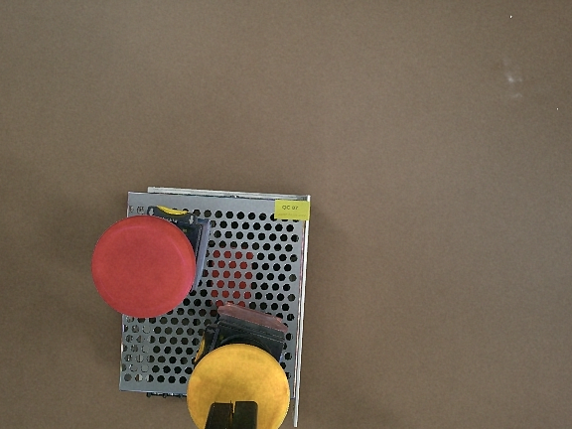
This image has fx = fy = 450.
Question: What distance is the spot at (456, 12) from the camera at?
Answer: 285 millimetres.

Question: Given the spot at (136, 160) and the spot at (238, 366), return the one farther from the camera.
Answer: The spot at (136, 160).

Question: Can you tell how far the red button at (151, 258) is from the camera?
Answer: 163 millimetres.

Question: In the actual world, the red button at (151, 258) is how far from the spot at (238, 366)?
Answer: 51 millimetres.

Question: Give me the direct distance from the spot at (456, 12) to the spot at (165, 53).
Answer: 181 millimetres.

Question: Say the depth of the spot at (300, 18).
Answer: 280 millimetres.

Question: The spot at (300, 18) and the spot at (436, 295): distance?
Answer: 192 millimetres.

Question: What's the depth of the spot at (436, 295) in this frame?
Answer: 291 millimetres.

